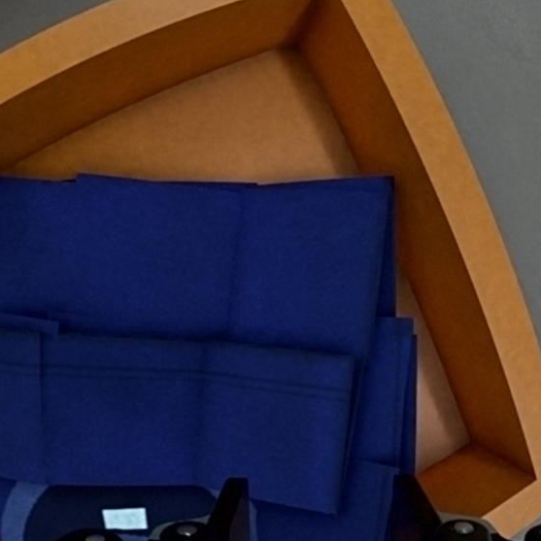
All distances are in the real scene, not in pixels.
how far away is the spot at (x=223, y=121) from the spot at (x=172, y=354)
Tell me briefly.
Around 0.119 m, point to point.
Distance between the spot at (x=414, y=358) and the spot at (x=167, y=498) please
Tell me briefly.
About 0.140 m apart.
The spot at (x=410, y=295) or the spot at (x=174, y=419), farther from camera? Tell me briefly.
It's the spot at (x=410, y=295).
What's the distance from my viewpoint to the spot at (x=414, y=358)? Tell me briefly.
Roughly 0.206 m from the viewpoint.
